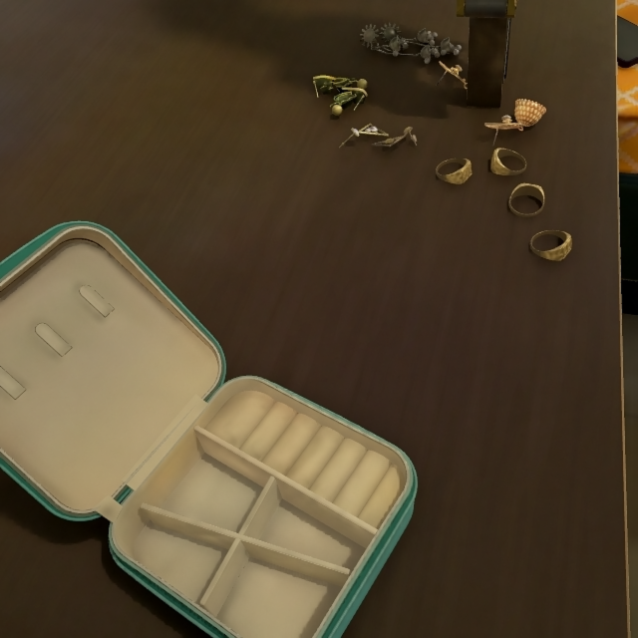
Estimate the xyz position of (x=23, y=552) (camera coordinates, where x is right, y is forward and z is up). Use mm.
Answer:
(-127, 303, -100)

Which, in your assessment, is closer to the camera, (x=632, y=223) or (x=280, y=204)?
(x=280, y=204)

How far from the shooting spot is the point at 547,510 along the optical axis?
0.948 feet

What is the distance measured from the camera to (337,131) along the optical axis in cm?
46.3

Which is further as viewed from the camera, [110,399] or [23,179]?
[23,179]

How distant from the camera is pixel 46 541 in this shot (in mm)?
305

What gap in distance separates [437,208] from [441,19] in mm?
208

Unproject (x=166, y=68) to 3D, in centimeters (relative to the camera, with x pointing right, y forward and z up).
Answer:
(-11.5, 53.4, 18.9)

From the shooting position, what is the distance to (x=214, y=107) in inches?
19.50

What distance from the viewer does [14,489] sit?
0.323m

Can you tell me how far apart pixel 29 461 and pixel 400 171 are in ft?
0.879

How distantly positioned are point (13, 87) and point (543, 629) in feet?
1.688

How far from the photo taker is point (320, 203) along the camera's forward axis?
0.420 metres

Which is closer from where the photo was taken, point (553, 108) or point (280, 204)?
point (280, 204)

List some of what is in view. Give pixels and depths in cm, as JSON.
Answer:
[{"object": "silver earring", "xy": [371, 36], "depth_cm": 51.2}]

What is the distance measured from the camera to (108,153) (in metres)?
0.476

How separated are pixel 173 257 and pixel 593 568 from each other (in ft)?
0.873

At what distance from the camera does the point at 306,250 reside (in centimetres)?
39.7
